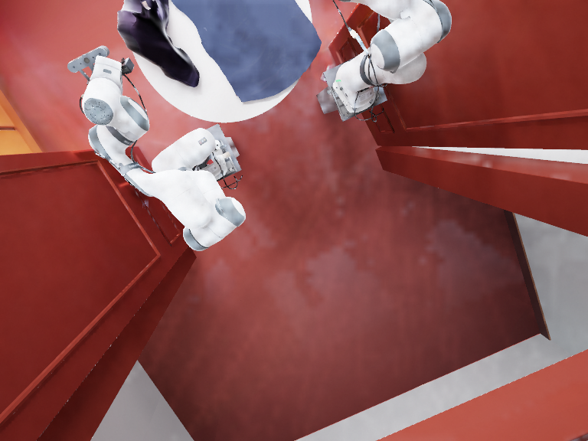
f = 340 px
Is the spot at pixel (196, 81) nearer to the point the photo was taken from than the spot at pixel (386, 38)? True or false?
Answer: false
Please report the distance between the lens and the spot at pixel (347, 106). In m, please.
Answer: 1.6 m
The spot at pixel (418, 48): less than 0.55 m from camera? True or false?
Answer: false
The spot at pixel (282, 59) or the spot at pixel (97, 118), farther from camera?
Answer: the spot at pixel (282, 59)
